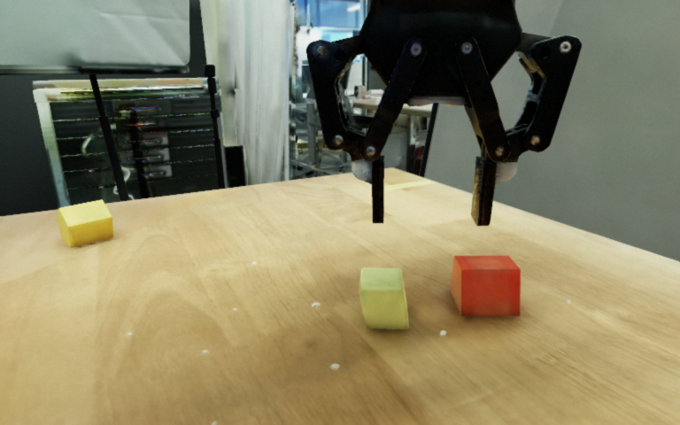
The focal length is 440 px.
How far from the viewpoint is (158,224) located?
499mm

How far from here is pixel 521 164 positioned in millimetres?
918

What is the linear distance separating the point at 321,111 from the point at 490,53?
9.3cm

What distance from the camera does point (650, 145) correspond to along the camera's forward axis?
680 millimetres

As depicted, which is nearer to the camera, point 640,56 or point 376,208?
point 376,208

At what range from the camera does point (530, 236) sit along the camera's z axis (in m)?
0.45

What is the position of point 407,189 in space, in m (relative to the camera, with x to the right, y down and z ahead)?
(0.097, -0.034, 0.635)

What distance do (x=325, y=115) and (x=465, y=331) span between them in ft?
0.54

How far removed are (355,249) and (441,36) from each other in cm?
23.5

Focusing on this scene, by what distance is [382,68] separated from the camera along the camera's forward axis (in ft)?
0.77

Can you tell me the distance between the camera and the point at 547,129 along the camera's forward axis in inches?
9.21

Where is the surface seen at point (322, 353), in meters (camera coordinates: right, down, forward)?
(-0.010, 0.085, 0.267)

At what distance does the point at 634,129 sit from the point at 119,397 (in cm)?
78.1

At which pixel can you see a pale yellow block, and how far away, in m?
[380, 305], 0.284 m

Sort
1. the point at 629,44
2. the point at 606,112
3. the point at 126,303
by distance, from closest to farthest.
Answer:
the point at 126,303
the point at 629,44
the point at 606,112

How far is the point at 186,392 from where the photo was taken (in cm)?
23.6

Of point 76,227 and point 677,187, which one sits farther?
point 677,187

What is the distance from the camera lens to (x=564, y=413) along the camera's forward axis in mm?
219
